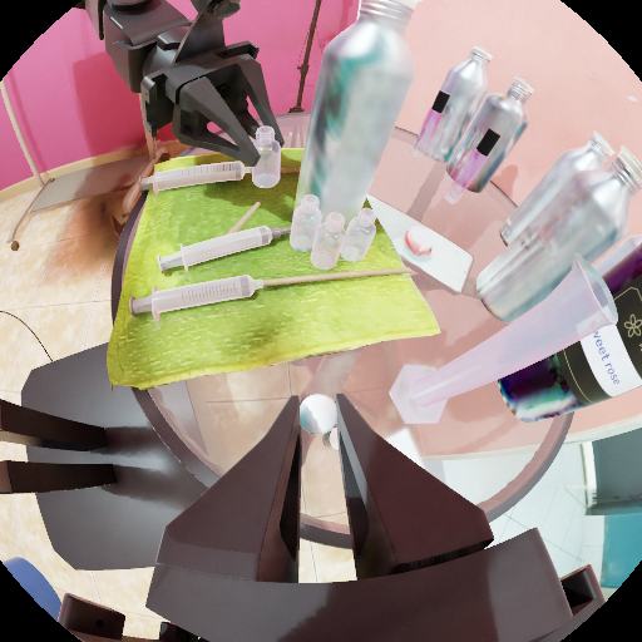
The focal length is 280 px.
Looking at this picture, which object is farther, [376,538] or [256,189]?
[256,189]

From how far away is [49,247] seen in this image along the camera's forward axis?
0.941 metres

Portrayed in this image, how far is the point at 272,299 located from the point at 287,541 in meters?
0.169

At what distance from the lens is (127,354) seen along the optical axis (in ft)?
0.556

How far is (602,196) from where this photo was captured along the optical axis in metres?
0.109

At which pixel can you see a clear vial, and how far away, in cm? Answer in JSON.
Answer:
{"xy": [322, 247], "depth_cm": 20.7}

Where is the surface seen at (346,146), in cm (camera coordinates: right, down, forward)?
(1.8, -12.1, 16.4)

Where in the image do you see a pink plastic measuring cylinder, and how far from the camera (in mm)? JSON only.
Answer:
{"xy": [559, 321], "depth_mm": 71}

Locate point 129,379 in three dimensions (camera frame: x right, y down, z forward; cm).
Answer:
(-13.7, 4.2, 16.2)

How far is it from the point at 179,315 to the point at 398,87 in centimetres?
22.1

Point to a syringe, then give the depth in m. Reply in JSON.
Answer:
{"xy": [222, 171], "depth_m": 0.248}

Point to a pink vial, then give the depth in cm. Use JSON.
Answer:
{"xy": [425, 139], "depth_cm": 34.2}

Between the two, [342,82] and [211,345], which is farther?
[211,345]

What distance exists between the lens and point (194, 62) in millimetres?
121

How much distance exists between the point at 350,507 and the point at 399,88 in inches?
8.58

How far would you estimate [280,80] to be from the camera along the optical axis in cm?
109.6

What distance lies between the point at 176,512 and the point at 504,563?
0.699 meters

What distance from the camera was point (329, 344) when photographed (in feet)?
0.669

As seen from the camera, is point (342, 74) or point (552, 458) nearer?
point (342, 74)

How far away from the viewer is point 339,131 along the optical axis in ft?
0.508

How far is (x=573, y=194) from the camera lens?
132mm
